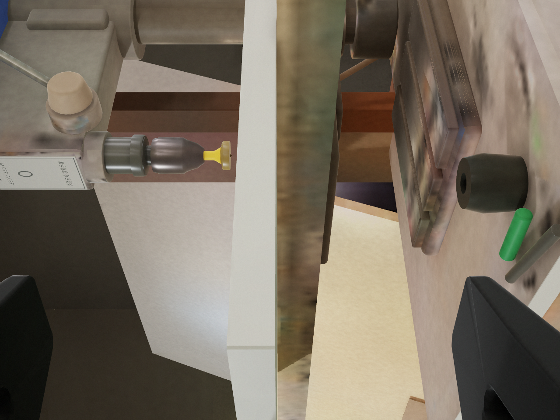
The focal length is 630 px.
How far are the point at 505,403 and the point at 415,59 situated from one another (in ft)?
2.504

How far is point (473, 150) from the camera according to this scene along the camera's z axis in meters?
0.653

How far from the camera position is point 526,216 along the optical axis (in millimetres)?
500

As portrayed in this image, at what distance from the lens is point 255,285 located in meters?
0.251

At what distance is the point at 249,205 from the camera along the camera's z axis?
0.904 ft

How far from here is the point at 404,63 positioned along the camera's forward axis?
2.810 feet

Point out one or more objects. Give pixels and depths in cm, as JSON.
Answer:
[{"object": "green cylinder", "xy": [525, 218], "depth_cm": 50.0}, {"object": "drill press handle", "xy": [73, 89], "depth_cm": 69.9}, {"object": "dark grey rod", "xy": [520, 267], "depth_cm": 50.9}]

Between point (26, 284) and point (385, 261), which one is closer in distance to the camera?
point (26, 284)

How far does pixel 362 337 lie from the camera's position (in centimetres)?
145.5

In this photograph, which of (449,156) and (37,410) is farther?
(449,156)

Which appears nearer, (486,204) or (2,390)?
(2,390)

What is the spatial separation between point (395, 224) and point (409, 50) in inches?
14.42

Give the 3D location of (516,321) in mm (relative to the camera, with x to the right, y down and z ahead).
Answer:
(27, 13, 72)

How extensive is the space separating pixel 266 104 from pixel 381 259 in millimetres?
927

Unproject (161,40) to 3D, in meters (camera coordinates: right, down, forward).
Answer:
(-0.170, -0.244, 0.908)

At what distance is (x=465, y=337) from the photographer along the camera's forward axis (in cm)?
8.7

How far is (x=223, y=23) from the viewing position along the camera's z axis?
88.7 cm

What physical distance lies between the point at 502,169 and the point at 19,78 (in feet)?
1.962
